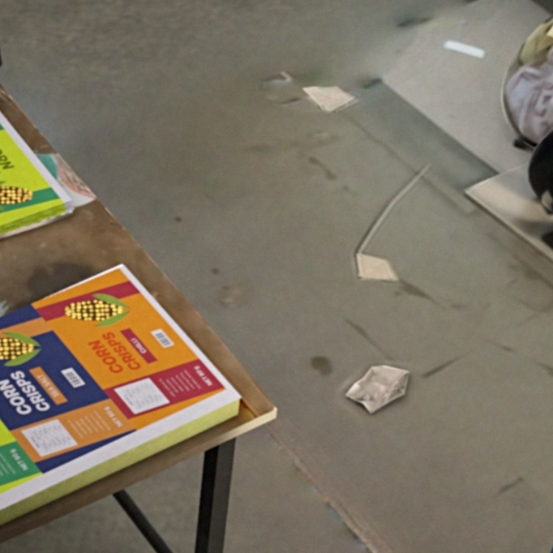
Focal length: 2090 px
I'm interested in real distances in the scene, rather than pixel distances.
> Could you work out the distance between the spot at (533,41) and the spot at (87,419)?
about 2.07 meters
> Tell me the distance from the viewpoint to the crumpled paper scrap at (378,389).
about 4.03 meters
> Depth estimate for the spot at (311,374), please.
about 4.07 meters
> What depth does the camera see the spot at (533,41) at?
about 4.69 meters
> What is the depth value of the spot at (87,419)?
about 2.93 meters
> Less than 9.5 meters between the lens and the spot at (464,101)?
yes
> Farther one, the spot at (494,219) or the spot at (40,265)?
the spot at (494,219)
